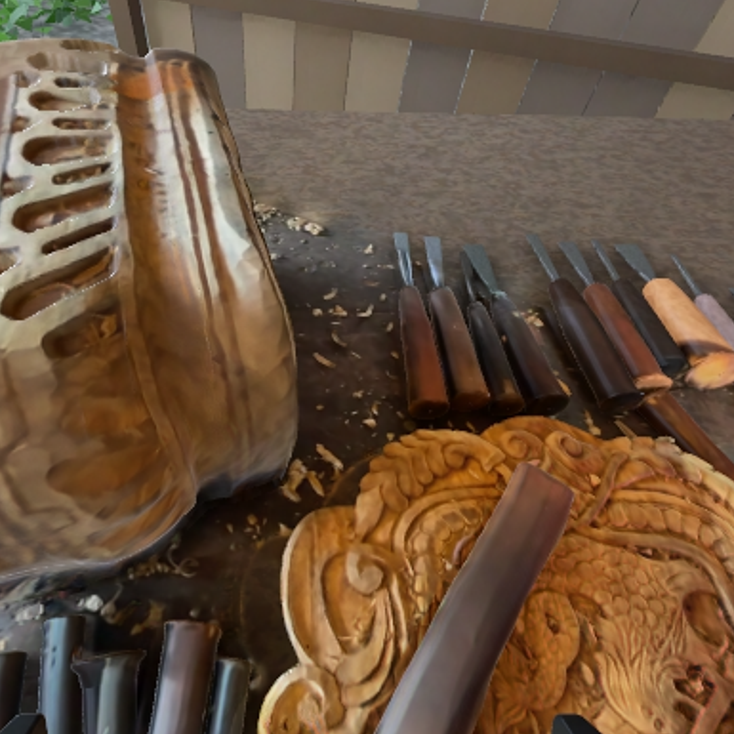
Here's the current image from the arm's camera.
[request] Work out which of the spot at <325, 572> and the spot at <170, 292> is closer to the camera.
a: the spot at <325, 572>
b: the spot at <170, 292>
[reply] b
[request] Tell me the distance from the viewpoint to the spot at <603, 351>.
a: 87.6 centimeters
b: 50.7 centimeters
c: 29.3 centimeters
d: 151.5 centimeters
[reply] b
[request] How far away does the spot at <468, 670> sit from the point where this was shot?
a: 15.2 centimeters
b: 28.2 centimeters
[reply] b
